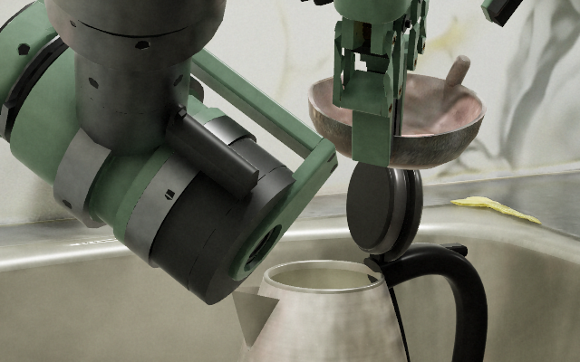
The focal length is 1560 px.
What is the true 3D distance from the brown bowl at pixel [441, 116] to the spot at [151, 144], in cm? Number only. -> 43
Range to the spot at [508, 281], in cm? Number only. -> 130
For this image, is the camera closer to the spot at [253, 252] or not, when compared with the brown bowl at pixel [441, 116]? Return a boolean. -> true
